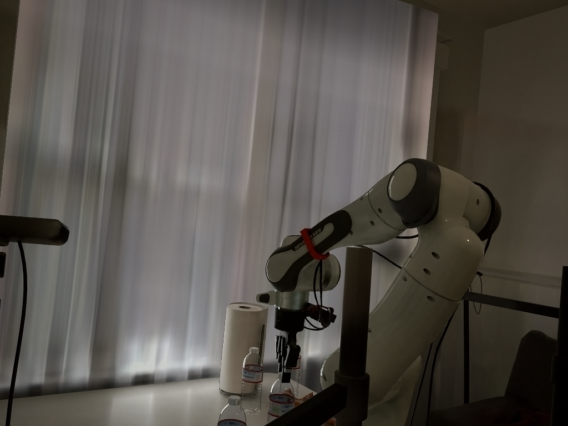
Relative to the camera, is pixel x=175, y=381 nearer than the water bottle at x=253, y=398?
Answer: no
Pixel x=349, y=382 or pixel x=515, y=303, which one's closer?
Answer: pixel x=349, y=382
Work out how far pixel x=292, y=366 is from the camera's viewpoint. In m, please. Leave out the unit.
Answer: 1.21
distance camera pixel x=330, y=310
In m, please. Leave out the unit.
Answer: 1.21
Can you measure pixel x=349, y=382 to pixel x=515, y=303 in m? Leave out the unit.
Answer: 0.92
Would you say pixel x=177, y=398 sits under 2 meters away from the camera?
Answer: yes
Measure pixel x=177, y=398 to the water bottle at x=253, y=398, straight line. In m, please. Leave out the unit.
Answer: 0.27
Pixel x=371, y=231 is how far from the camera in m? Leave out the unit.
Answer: 1.01
